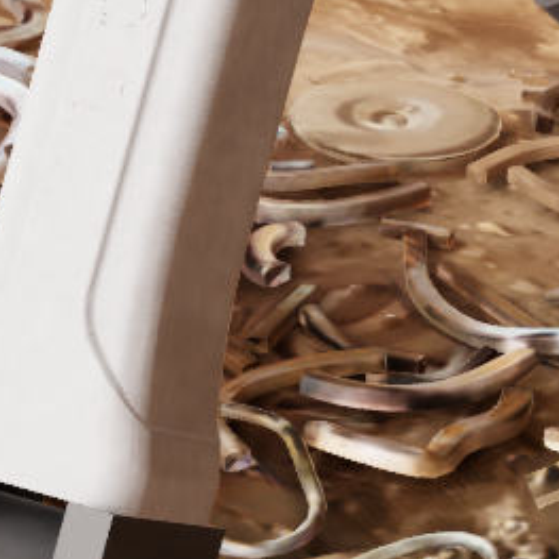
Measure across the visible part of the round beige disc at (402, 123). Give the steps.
Real span: about 9.4 cm
Edge pixels: (289, 117), (499, 129)
Apparent span = sqrt((499 - 289)^2 + (129 - 117)^2) = 210 px
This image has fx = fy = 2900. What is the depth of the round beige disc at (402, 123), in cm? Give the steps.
Depth = focal length * real span / apparent span = 2900 * 9.4 / 210 = 129.8 cm
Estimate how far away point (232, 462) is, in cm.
101.1
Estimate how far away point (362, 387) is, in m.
1.053
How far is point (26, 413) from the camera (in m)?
0.673
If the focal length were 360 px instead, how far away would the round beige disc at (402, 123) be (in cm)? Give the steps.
Depth = focal length * real span / apparent span = 360 * 9.4 / 210 = 16.1 cm
